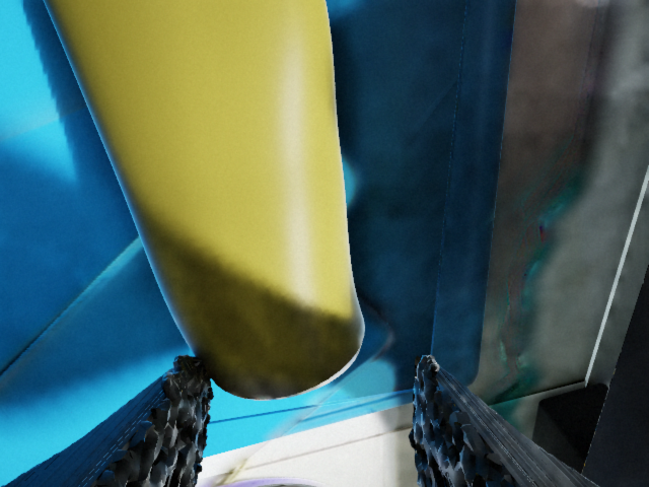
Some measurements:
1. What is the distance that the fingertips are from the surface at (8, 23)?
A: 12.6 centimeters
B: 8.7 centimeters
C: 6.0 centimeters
B
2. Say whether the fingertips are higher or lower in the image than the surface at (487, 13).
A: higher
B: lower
B
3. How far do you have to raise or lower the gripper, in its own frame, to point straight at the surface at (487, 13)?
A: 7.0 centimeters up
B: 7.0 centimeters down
A
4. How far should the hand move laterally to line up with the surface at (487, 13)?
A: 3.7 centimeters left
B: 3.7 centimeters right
B
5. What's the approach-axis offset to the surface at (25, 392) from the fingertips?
1.4 centimeters.
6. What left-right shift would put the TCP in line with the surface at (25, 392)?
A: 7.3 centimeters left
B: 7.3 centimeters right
A
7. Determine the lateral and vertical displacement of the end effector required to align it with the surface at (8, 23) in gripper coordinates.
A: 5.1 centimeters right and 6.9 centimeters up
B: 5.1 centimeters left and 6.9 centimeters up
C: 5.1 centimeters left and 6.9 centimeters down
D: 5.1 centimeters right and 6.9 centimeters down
B
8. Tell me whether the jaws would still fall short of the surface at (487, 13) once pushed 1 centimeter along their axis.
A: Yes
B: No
A
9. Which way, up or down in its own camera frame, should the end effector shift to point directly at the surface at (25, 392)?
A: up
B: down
B
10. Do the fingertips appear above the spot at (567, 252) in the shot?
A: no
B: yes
A
